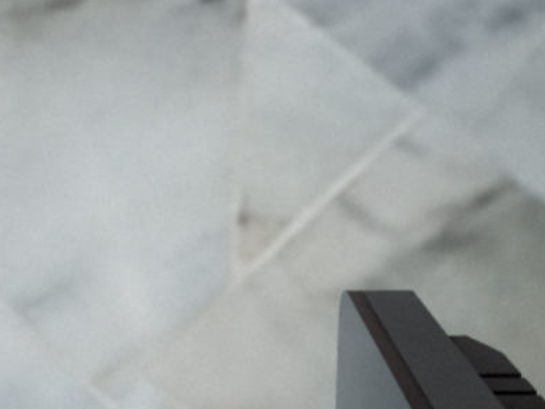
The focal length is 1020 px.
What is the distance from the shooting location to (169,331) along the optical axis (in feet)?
2.864

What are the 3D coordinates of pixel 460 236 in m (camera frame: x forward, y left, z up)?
(0.875, -0.158, -0.027)

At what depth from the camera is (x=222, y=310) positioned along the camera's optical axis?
87.3 cm

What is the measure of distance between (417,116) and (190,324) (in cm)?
25.9

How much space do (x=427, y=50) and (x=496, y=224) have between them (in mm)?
158

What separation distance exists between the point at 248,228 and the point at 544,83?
26.9 cm

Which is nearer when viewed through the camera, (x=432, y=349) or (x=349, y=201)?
(x=432, y=349)

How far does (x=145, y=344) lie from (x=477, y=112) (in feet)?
1.114

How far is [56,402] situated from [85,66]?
0.293 meters

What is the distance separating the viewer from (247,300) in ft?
2.863

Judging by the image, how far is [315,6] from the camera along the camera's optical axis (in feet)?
2.711

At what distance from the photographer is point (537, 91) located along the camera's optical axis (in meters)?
0.855

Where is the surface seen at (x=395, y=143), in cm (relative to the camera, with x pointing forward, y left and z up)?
(85.4, -10.1, 5.1)

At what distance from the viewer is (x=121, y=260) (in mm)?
857

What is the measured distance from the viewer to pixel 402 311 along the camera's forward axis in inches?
3.74

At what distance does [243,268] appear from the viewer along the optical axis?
2.843ft

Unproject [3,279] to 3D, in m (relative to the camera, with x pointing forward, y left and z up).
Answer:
(0.852, 0.228, -0.064)

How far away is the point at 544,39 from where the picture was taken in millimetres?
846

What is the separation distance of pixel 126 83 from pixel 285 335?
0.254 metres
